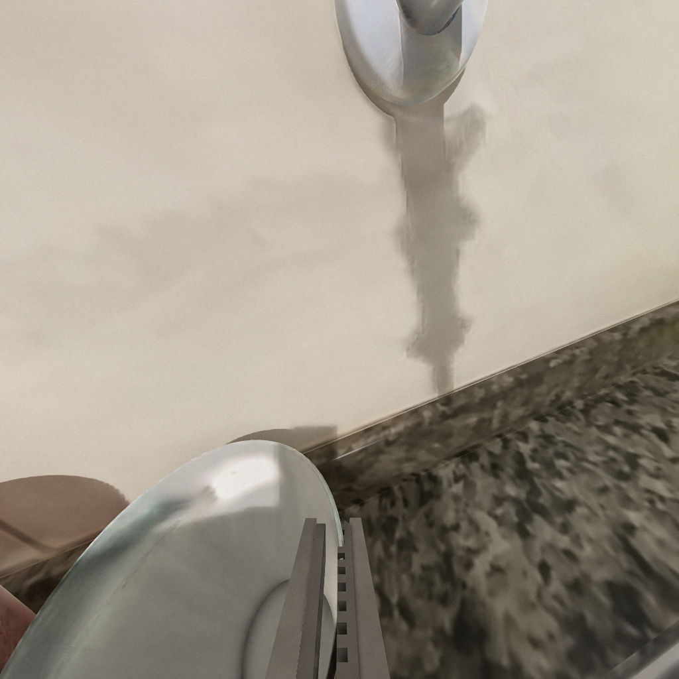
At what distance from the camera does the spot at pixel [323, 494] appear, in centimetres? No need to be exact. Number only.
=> 8
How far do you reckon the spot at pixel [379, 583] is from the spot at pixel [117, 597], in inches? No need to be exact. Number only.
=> 5
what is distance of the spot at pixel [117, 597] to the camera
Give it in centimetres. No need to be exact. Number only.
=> 8
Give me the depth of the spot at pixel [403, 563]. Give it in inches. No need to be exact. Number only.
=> 6
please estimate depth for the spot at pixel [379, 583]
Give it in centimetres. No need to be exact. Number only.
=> 14
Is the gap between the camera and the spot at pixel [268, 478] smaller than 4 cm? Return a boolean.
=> false
